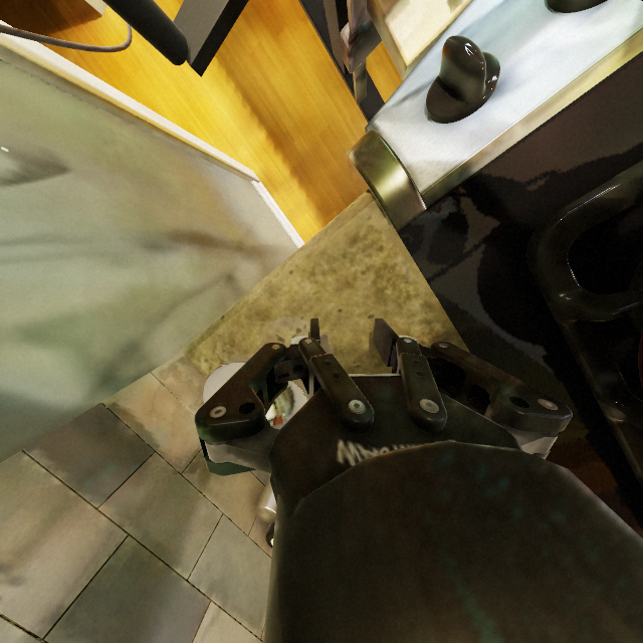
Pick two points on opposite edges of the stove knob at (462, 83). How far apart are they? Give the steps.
Real span ≈ 4.3 cm
Opposite edges: (438, 75), (492, 93)
Span in pixels = sqrt((492 - 438)^2 + (93 - 75)^2) = 57 px
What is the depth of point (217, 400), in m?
0.079
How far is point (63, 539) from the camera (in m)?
0.147
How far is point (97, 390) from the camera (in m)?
0.210
